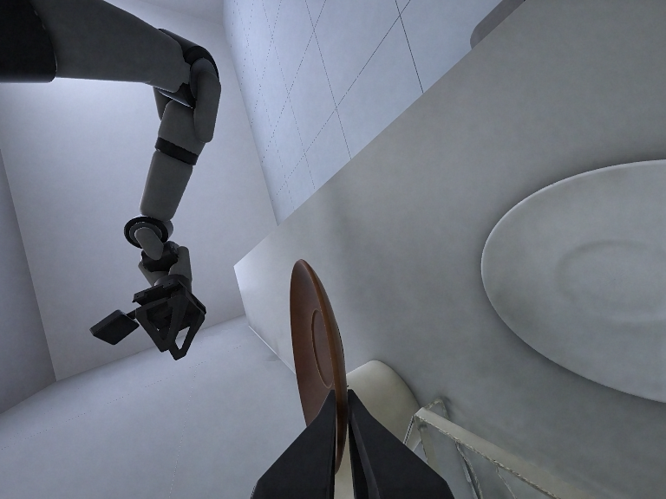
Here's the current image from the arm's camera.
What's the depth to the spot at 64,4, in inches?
approximately 7.3in
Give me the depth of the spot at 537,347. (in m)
approximately 0.162m
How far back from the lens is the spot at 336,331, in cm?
approximately 12.3cm
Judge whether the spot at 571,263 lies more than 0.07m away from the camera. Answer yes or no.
yes
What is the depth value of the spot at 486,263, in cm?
approximately 17.9cm
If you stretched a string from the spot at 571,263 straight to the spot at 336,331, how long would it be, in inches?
approximately 6.7in
